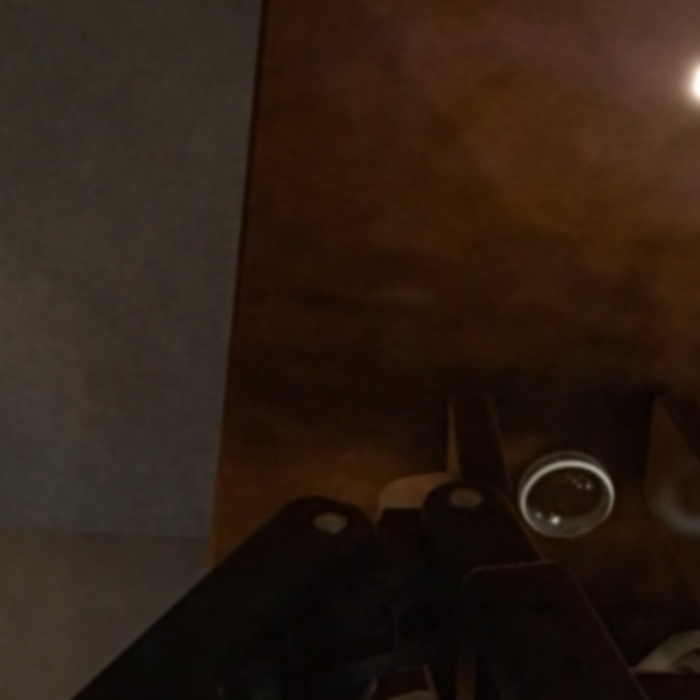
Find the depth of the surface at column 288, row 134. (in m) Roughly is fine. Digits only.
0.15
Need depth of the surface at column 396, row 426 from the camera. (in m) Roughly is fine. Digits only.
0.18
What's the spatial distance between the clear round disc near column 551, row 505 and the surface at column 400, row 661 in m? Roughly is fine. Digits only.
0.06
Using depth, how far is the surface at column 527, row 259 from the surface at column 83, row 30 in m? Roughly is fine. Digits only.
0.84
Which of the surface at column 25, row 326 or the surface at column 83, row 30 is the shorter distance from the camera?
surface at column 83, row 30
How far away from the viewer does the clear round disc near column 551, row 505 sit in m? Roughly is fine. Digits only.
0.17
How far does the surface at column 527, row 259 lie from the point of view of this shot in m? Roughly is fine. Digits only.
0.16
